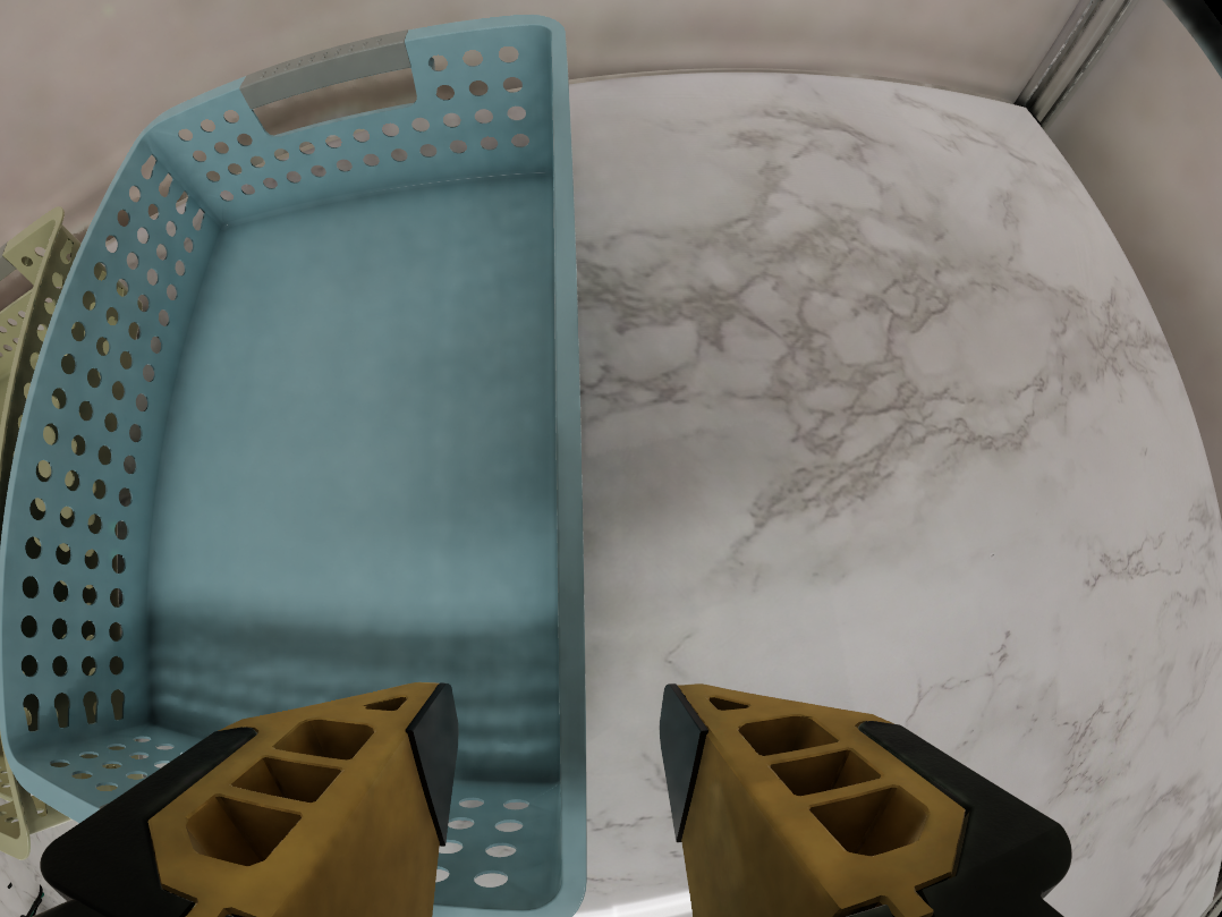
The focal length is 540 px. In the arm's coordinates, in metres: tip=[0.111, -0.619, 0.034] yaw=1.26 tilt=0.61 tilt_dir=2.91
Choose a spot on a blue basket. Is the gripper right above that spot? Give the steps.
Blue basket: pixel (380, 429)
Where the gripper would land: (561, 688)
Gap right in the picture: about -0.077 m
Gap up in the picture: about 0.086 m
Picture right, in the arm's axes = (cos(yaw), sin(yaw)) = (cos(1.26), sin(1.26)) = (0.306, 0.952)
Picture up, in the arm's axes = (-sin(yaw), cos(yaw)) = (-0.952, 0.306)
Move = gap right * picture right + gap up * picture up = -0.077 * (0.306, 0.952) + 0.086 * (-0.952, 0.306) = (-0.105, -0.047) m
Goal = tip + move = (0.111, -0.619) + (-0.105, -0.047) = (0.006, -0.666) m
Distance to move = sqrt((-0.105)^2 + (-0.047)^2) = 0.115 m
Lined up (within 0.02 m)? 0.115 >= 0.02, so no
